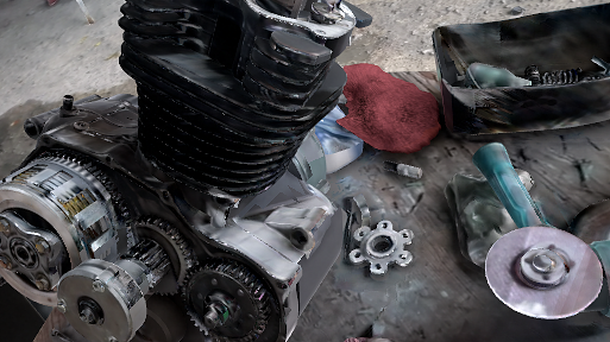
[request] Is the clutch star plate seen at (377,236) at a shallower depth than point (213,121)? Write 1 for yes and 0 for no.
[reply] 0
[request] Distance from camera: which is greater, point (339,190) or point (100,103)?
[reply] point (339,190)
[request] Is the gap between the camera and the motorcycle engine seen at (117,213) smaller than 120 centimetres? Write 1 for yes and 0 for no.
[reply] 1
[request] What's the camera's distance to the angle grinder seen at (577,283)? Roughly is fine. Spell it out.
[reply] forty-eight centimetres
[request] what's the real distance the motorcycle engine seen at (117,213) to the angle grinder seen at (577,283)
Roughly is fine. Spell it out.
[reply] thirty-eight centimetres
[request] Calculate the distance from the clutch star plate seen at (377,236) to the red rag seen at (372,113). Roughly is fine. Spell it out.
[reply] seventeen centimetres
[request] So how far away from us is the red rag seen at (372,113) in this picture? Roughly is fine. Spell it out.
[reply] seventy-five centimetres
